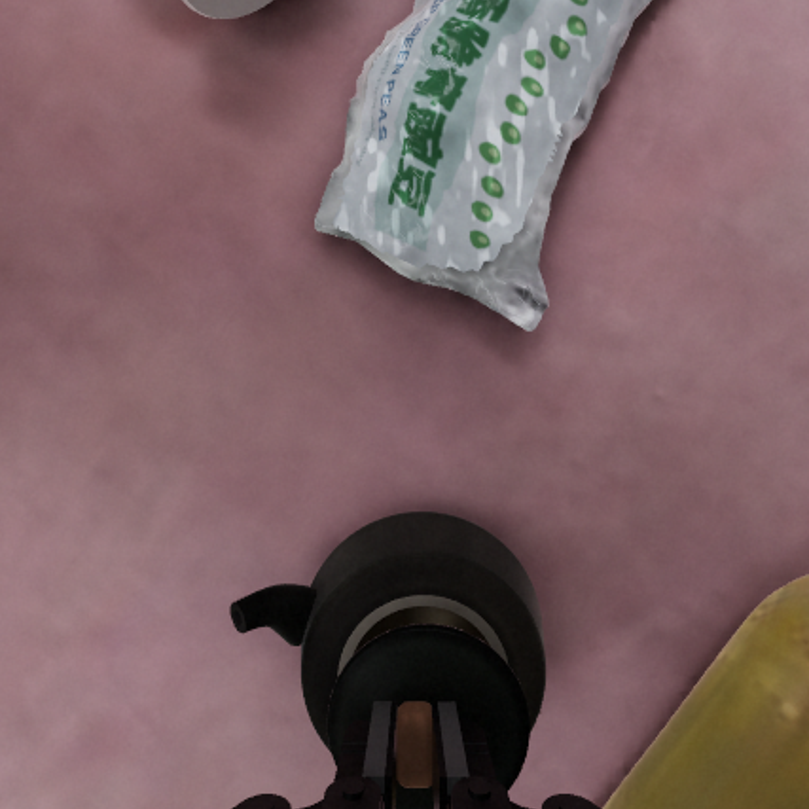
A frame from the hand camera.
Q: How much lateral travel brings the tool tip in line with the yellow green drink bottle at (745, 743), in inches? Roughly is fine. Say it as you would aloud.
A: right four inches
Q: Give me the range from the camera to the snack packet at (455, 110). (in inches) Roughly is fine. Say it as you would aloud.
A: nine inches
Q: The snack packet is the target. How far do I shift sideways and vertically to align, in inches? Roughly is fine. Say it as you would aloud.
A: right one inch / up eight inches
